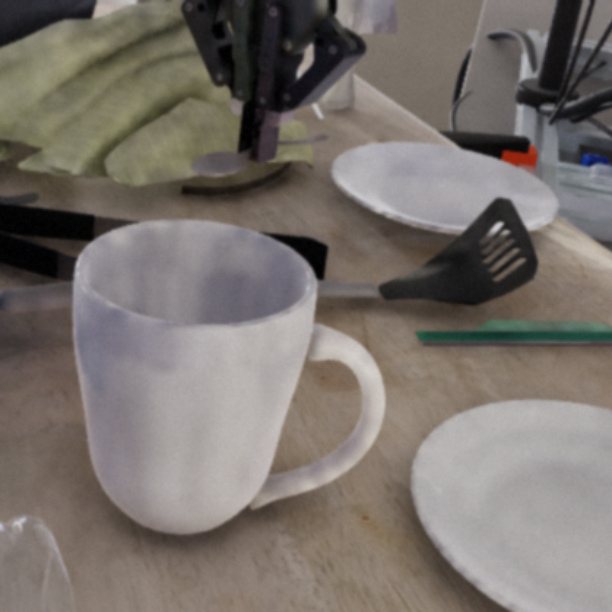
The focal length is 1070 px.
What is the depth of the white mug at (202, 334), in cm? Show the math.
True size ≈ 13.0 cm
Endpoints: (158, 220), (268, 502)
Apparent size = √((268 - 158)² + (502 - 220)²) = 303 px
Depth = focal length × true size / apparent size = 1070 × 13.0 / 303 = 45.9 cm
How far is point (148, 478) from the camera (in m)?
0.42
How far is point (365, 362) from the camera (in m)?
0.43
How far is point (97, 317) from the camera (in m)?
0.39
